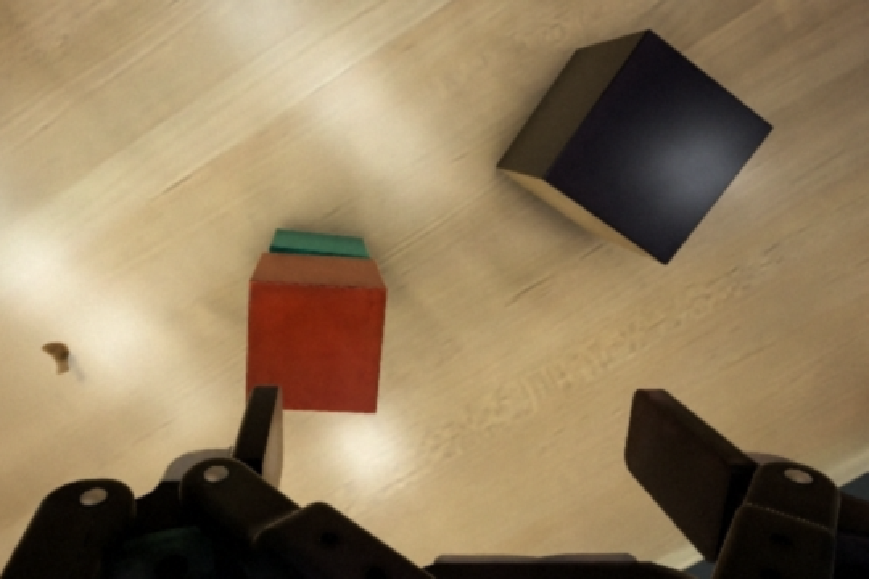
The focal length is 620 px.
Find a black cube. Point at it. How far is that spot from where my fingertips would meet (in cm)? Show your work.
Where the fingertips would meet: at (448, 397), depth ≈ 16.5 cm
Black cube: at (649, 106), depth ≈ 23.8 cm
Forward = object depth − fingertip depth = 23.8 − 16.5 = 7.3 cm
Right of the fingertips ≈ 8.8 cm
Down from the fingertips ≈ -9.9 cm
Distance = √(forward² + right² + down²) = √(7.3² + 8.8² + (-9.9)²) = 15.1 cm
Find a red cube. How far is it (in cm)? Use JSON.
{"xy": [288, 304], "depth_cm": 22.3}
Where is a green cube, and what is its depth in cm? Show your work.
Position in the image: (311, 242)
Opposite edges: (272, 240), (366, 248)
Span in the image = √((366 − 272)² + (248 − 240)²) = 94 px
Physical span ≈ 4.4 cm
Depth = focal length × physical span ÷ span in the image = 620 × 4.4 ÷ 94 = 29.0 cm
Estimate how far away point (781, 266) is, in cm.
33.0
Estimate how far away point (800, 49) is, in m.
0.301
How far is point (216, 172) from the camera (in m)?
0.302
